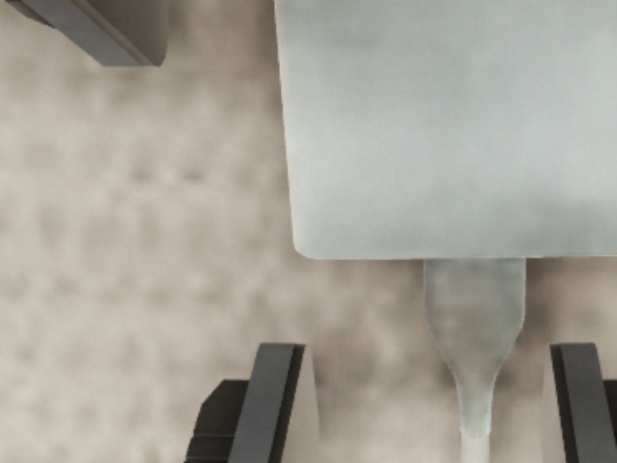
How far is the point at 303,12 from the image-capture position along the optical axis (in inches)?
4.81

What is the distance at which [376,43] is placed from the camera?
12.2 cm

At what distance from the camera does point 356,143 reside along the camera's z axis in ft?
0.417

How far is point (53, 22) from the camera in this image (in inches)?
4.55

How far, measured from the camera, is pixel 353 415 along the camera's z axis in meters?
0.175

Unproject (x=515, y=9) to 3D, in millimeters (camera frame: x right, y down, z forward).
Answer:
(25, -26, 118)

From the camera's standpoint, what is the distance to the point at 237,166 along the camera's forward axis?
0.526 ft

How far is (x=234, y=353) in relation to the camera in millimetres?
173

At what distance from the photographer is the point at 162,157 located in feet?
0.530

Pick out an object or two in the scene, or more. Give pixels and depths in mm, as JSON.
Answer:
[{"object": "cable plug", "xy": [480, 295], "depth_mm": 143}]

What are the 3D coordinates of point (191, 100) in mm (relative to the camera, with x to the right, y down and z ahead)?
(-17, -20, 158)
